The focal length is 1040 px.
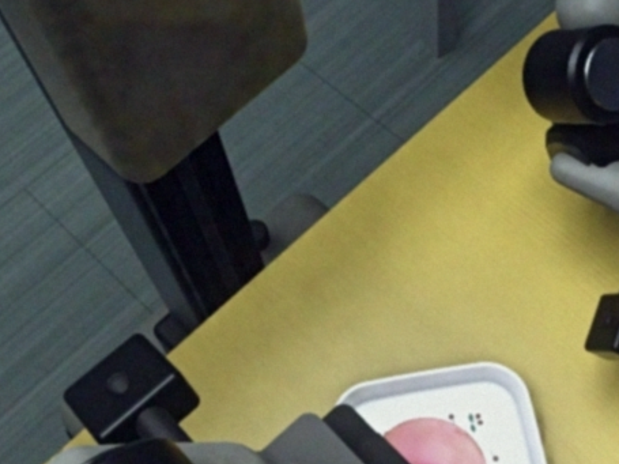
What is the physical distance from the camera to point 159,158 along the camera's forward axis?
2.268ft

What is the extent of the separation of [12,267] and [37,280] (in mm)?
52

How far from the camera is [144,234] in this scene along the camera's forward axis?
3.398 feet

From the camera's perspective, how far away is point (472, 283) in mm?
813

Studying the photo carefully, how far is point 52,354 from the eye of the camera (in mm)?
1659

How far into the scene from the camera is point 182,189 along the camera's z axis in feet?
3.236

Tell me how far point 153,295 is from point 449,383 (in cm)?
98.4

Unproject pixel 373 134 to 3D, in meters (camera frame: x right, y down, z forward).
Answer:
(0.112, -0.169, 1.785)

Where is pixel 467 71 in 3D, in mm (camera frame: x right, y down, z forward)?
(281, -284, 1825)

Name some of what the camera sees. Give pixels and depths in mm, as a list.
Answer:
- white square dish (487,395): 765 mm

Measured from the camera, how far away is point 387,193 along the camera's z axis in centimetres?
86.0

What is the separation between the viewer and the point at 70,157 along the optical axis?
6.015 feet

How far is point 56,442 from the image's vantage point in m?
1.590
